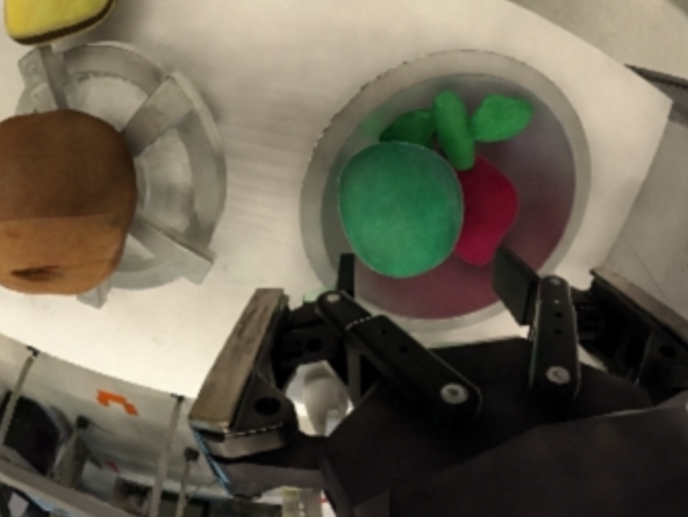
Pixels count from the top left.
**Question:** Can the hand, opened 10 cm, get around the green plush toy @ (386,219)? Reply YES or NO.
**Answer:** YES

